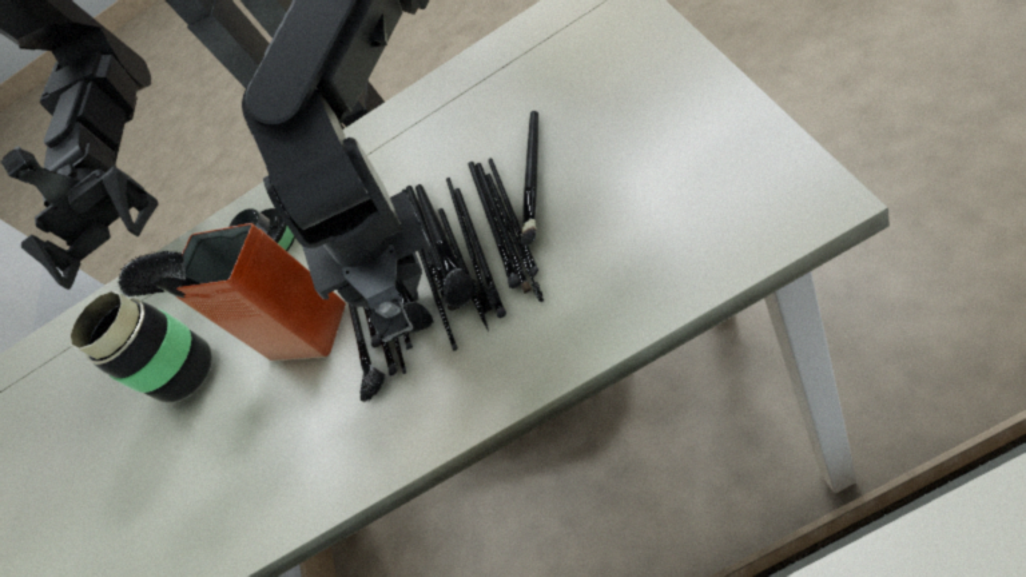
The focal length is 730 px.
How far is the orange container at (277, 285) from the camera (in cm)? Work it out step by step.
Real span ≈ 16.6 cm
Edge pixels: (187, 242), (333, 341)
Apparent span = √((333 − 187)² + (341 − 242)²) = 176 px
Distance = focal length × real span / apparent span = 730 × 16.6 / 176 = 68.9 cm
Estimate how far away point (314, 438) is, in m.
0.681
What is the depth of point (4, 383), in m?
0.964
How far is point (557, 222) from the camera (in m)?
0.695
